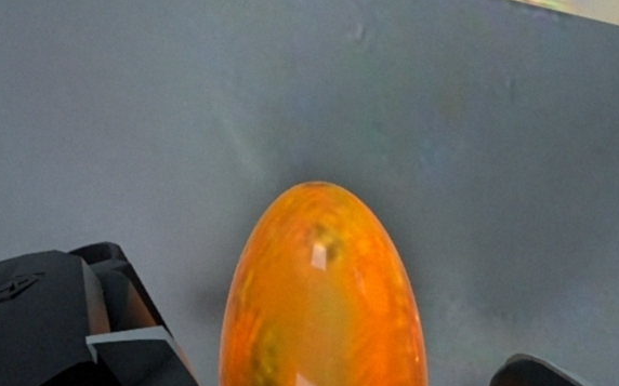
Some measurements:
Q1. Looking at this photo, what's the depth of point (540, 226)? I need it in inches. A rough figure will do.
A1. 5 in

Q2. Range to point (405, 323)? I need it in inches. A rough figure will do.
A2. 3 in

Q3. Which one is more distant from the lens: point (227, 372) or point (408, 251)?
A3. point (408, 251)

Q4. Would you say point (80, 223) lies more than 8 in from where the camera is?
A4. no

